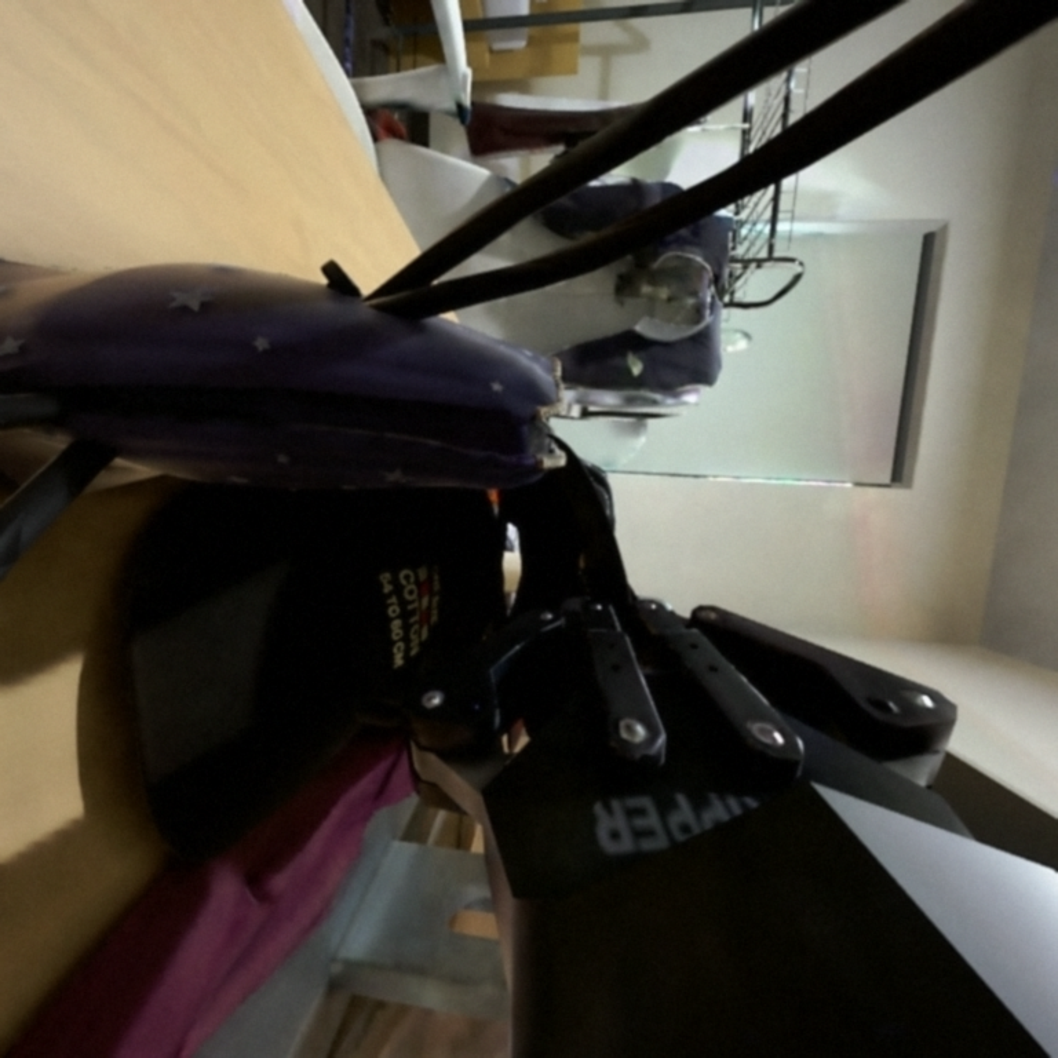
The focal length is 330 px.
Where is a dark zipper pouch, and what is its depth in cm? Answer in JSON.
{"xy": [175, 351], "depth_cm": 5.8}
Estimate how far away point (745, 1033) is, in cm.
2.5
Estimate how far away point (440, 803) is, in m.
0.08
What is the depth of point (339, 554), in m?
0.16
